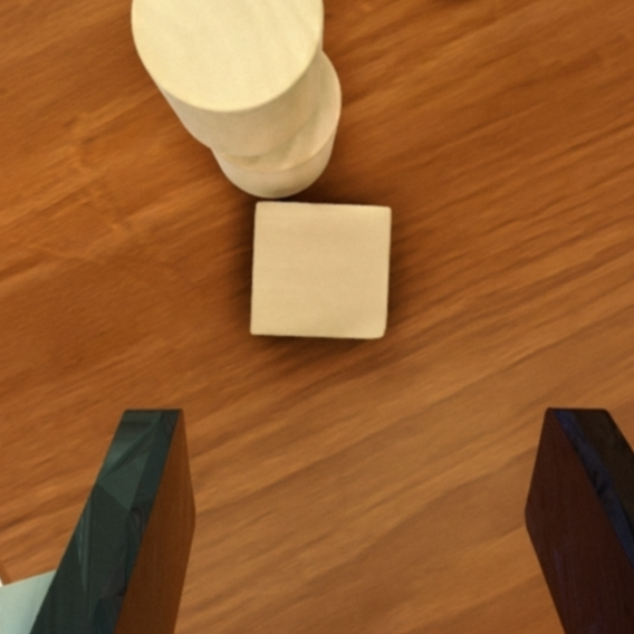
- Estimate how far from the lens the wooden cylinder near (x=286, y=178) is.
[A] 13.6 cm
[B] 7.5 cm
- [A]
- Depth estimate for the block near (x=295, y=263), please.
[A] 7.6 cm
[B] 14.4 cm
[C] 4.0 cm
[D] 27.2 cm
- [B]
- What's the camera's distance to the spot at pixel (x=458, y=116)?
[A] 1.6 cm
[B] 3.4 cm
[C] 7.3 cm
[D] 15.9 cm
- [D]
- whether the spot at pixel (x=604, y=614) is farther from the viewer than the spot at pixel (x=346, y=355)
[A] Yes
[B] No
- [B]
- Could you estimate how far the spot at pixel (x=575, y=240) is from the camera?
[A] 16.0 cm
[B] 35.1 cm
- [A]
- What's the z-distance of the spot at pixel (x=229, y=508) from the camera?
[A] 65.0 cm
[B] 7.9 cm
[C] 32.2 cm
[D] 15.9 cm
- [D]
- Quick one: depth of the spot at pixel (x=492, y=630)?
[A] 7.9 cm
[B] 3.8 cm
[C] 16.2 cm
- [C]
- What's the distance to the spot at pixel (x=266, y=239) from the camera position?
[A] 6.5 cm
[B] 3.0 cm
[C] 14.3 cm
- [C]
